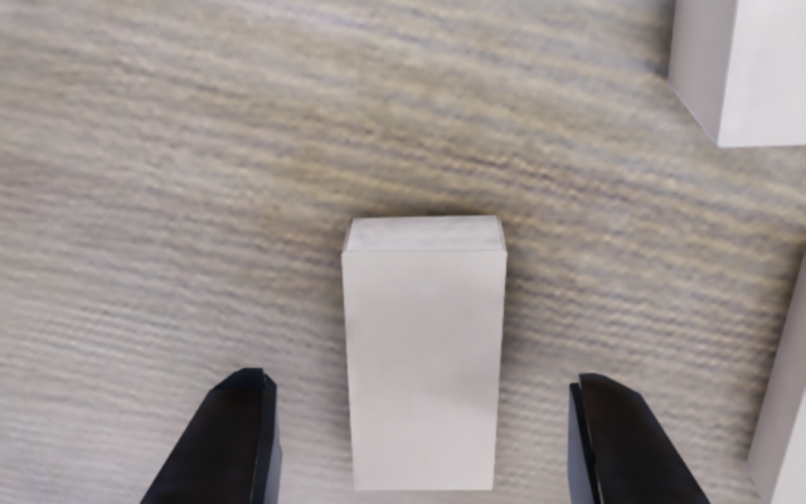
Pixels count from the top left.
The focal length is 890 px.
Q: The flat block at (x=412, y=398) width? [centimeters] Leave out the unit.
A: 3.1
